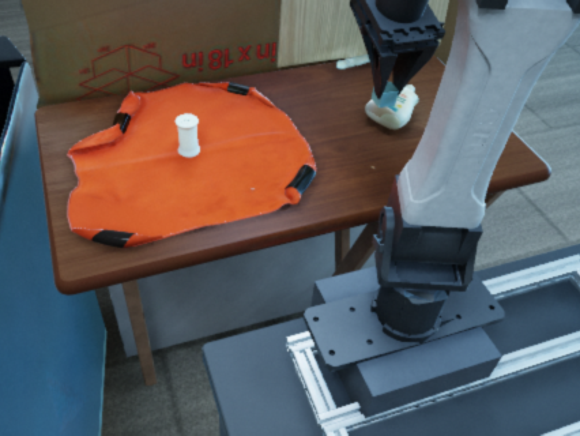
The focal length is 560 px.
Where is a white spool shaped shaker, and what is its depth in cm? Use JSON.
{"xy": [189, 128], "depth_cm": 70.5}
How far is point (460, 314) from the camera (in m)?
0.575
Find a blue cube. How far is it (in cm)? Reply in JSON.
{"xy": [387, 96], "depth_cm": 70.8}
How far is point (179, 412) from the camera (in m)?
1.289
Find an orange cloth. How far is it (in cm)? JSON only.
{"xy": [134, 209], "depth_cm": 66.6}
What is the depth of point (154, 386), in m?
1.333
